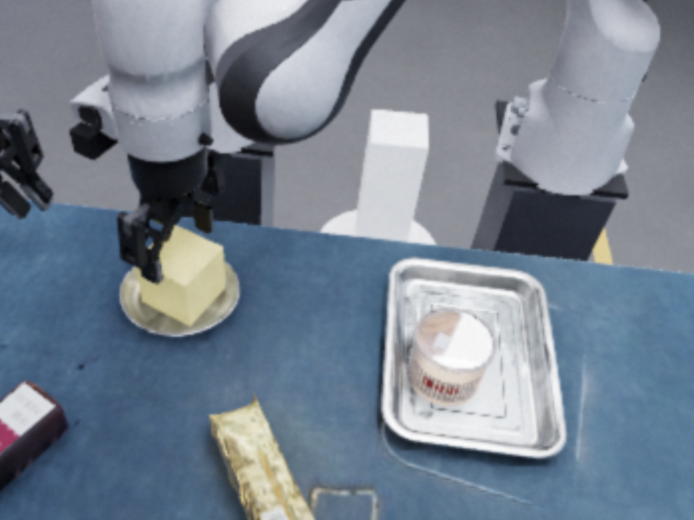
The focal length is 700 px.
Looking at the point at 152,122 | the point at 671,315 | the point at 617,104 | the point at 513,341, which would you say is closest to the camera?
the point at 152,122

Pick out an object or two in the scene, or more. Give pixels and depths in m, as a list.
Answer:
- dark juice bottle [14, 449]: 0.603 m
- silver tray [513, 387]: 0.763 m
- gold snack package [242, 427]: 0.646 m
- short cylindrical jar [429, 379]: 0.711 m
- round metal plate [210, 313]: 0.791 m

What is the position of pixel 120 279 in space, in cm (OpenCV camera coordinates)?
(-27.0, 2.4, 81.4)

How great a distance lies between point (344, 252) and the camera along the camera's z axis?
0.884 metres

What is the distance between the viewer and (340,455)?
2.245ft

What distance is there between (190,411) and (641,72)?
0.678 metres

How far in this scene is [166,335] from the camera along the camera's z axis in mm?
764

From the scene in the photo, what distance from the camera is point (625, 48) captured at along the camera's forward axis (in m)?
0.864

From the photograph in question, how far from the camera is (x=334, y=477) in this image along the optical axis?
2.189 ft

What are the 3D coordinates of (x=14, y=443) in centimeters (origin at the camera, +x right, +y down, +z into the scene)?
(-30.0, 16.6, 60.4)

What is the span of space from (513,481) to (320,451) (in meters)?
0.189

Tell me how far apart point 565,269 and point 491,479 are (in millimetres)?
322

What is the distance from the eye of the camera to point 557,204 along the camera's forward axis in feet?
3.338

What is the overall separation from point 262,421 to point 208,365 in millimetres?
121

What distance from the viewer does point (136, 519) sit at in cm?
61.6

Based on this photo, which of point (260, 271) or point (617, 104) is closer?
point (260, 271)

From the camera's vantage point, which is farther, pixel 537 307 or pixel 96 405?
pixel 537 307

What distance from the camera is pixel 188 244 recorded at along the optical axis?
0.769 metres
